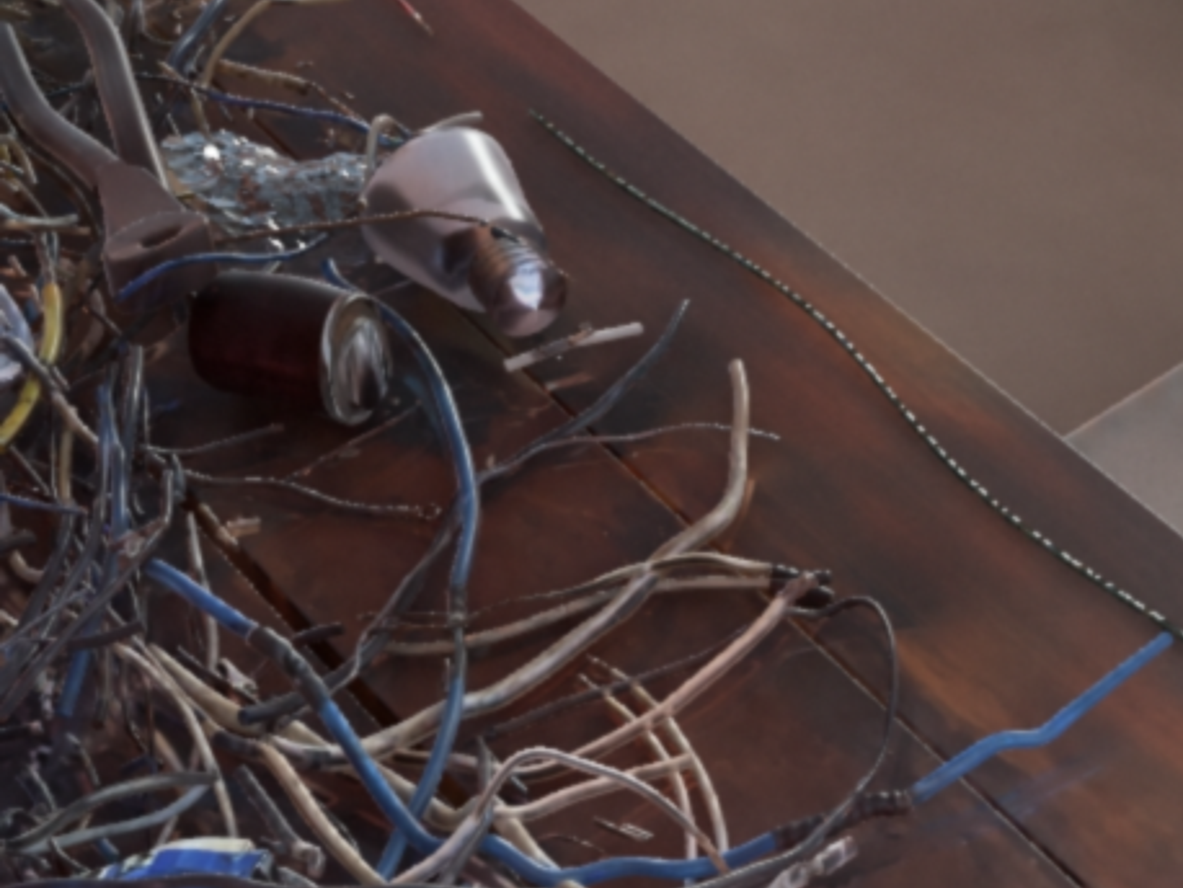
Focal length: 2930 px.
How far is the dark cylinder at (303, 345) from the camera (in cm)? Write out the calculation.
Real size ≈ 6.3 cm
Edge pixels: (188, 315), (392, 369)
Size in the image = √((392 − 188)² + (369 − 315)²) = 211 px
Distance = focal length × real size ÷ size in the image = 2930 × 6.3 ÷ 211 = 87.5 cm
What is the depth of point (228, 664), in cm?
82.9
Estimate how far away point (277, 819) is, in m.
0.758
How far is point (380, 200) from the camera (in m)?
0.919
